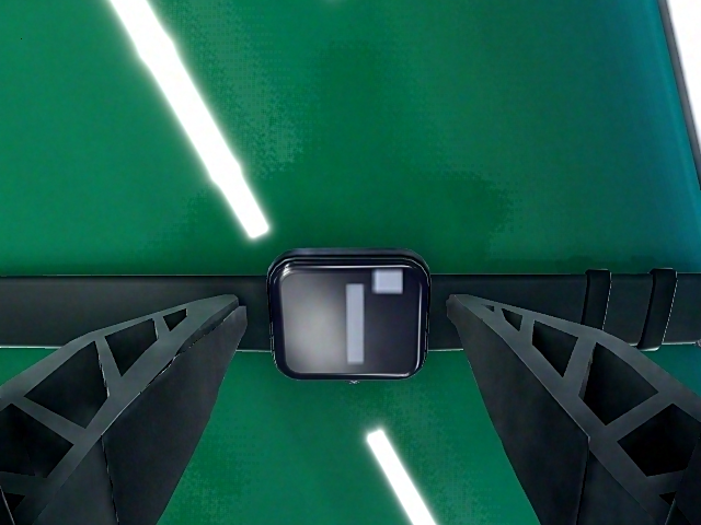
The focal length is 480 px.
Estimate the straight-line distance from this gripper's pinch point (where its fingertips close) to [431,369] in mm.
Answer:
34

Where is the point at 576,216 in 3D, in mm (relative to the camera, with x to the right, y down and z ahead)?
(59, -12, 125)

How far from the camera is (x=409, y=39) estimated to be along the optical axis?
111 mm

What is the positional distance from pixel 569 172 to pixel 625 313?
4.1cm

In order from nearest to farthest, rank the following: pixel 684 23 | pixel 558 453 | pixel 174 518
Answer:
pixel 558 453
pixel 684 23
pixel 174 518

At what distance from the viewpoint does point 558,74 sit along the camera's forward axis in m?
0.113

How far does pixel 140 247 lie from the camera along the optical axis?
12.8 cm

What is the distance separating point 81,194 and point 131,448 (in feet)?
0.259

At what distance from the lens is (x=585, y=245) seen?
0.127 meters

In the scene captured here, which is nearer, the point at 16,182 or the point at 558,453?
the point at 558,453

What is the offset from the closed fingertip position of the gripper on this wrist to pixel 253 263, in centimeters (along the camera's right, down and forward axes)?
(-2.5, -1.2, 0.3)

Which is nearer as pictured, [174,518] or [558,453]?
[558,453]

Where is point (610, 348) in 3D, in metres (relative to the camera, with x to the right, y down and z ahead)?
(0.045, 0.015, 0.083)

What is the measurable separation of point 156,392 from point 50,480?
0.020 m

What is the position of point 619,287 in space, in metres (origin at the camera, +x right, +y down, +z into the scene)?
(0.070, 0.006, 0.125)

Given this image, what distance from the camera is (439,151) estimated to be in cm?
11.9

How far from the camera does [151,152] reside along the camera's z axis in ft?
0.392

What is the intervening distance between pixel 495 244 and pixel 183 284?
8.2 centimetres

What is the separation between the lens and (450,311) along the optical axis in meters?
0.120

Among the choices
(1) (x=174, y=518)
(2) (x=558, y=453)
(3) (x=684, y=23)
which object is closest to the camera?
(2) (x=558, y=453)

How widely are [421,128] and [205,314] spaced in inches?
2.64

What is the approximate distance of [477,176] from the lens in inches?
4.78

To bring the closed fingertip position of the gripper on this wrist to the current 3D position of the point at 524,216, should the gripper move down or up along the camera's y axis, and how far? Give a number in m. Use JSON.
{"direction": "up", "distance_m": 0.024}

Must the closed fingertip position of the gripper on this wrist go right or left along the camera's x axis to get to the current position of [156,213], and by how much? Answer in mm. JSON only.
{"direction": "left", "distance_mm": 49}

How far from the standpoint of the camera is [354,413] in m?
0.146
